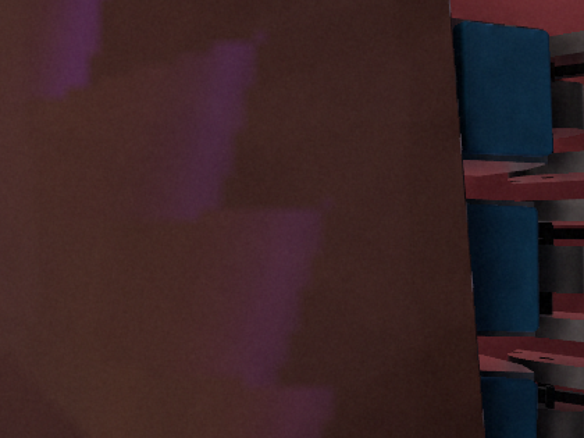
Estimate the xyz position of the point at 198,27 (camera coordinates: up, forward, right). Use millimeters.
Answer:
(40, 122, -20)

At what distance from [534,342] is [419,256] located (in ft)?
0.306

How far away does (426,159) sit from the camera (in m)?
0.100

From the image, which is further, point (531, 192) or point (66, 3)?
point (531, 192)

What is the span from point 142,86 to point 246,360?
0.211 ft

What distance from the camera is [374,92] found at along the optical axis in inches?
4.10

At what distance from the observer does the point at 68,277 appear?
5.62 inches

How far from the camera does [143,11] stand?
129 mm

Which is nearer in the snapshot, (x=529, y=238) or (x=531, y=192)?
(x=529, y=238)

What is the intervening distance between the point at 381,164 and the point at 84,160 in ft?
0.246

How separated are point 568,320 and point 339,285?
1.73 inches

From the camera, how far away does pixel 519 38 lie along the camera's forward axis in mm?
106

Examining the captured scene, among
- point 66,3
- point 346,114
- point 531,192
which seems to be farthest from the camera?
point 531,192

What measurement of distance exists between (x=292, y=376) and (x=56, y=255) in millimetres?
71

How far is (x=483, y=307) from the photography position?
0.107 meters

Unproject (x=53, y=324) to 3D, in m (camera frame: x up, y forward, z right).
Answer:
(-0.027, 0.146, -0.062)

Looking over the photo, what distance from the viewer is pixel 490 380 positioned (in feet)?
0.355

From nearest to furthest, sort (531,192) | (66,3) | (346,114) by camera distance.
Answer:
(346,114), (66,3), (531,192)

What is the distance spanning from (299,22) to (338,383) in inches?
2.62

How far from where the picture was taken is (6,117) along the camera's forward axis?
0.154 m

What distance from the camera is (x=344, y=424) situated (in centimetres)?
10.8

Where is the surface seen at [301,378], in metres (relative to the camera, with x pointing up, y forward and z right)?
(-0.030, 0.112, 0.001)

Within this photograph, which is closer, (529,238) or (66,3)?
(529,238)
